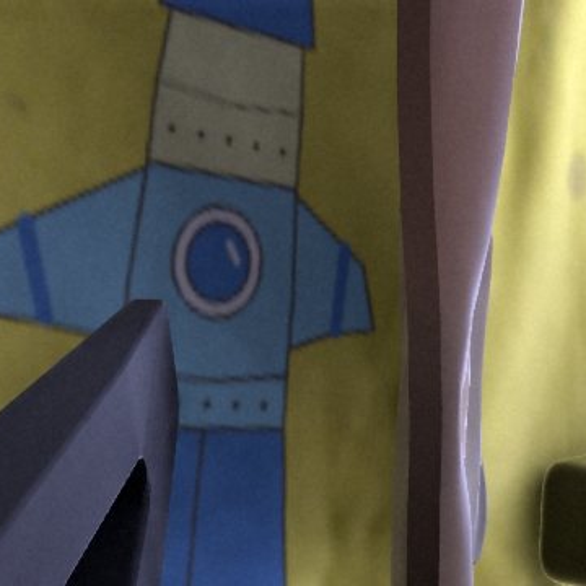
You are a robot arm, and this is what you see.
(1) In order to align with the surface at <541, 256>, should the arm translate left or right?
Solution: right
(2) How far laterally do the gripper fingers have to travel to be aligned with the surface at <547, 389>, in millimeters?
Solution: 50 millimetres right
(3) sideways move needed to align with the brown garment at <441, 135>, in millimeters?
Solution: 4 millimetres right
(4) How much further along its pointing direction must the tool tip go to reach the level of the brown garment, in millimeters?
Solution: ~11 millimetres
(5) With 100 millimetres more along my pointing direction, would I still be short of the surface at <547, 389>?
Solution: yes
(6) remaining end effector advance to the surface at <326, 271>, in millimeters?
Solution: ~199 millimetres
